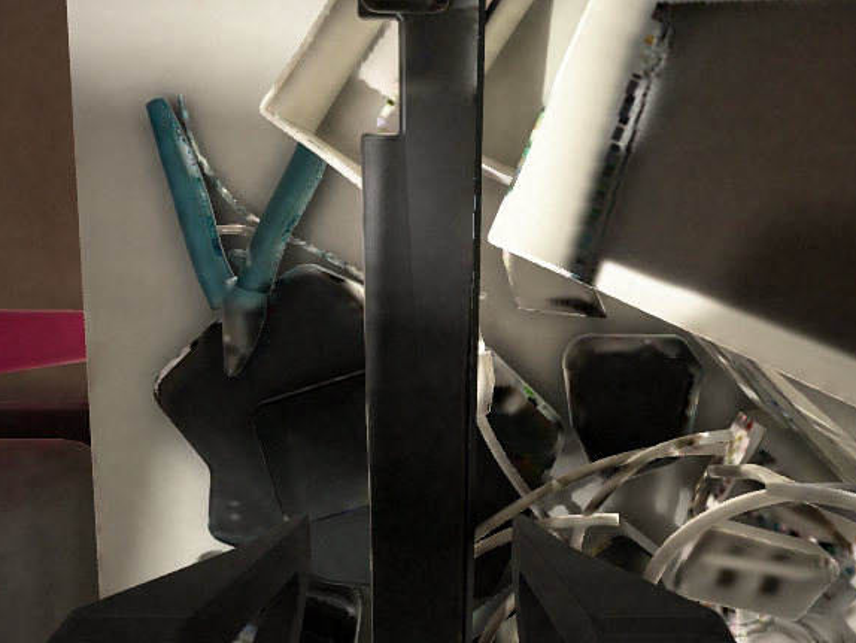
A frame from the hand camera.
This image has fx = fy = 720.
Depth-wise, along the approach, pixel column 495, row 314 lies in front of the fingers by 0.086 m.
Moving straight along its axis, the tool tip reaches the level of the teal cutting pliers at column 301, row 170 after 0.089 m.
To point right at the teal cutting pliers, I need to shift 0.039 m to the left and 0.080 m up.
The lateral and vertical move bringing the gripper in line with pixel column 495, row 314 is 0.027 m to the right and 0.031 m up.
